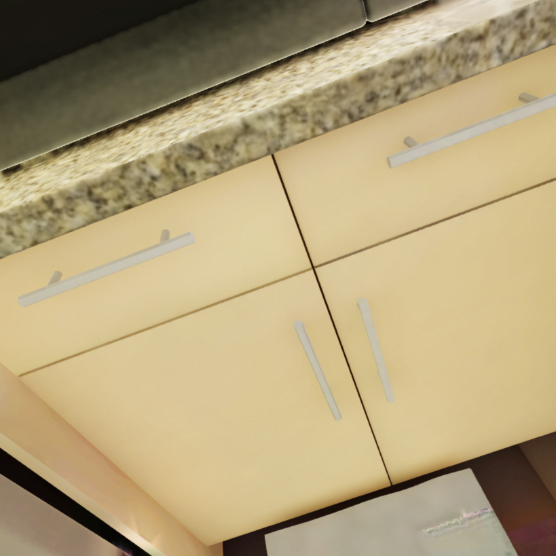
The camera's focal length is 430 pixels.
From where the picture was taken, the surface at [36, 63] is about 404 mm away.
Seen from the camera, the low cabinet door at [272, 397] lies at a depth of 625 mm.
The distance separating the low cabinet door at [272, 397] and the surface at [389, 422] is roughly 216 mm.
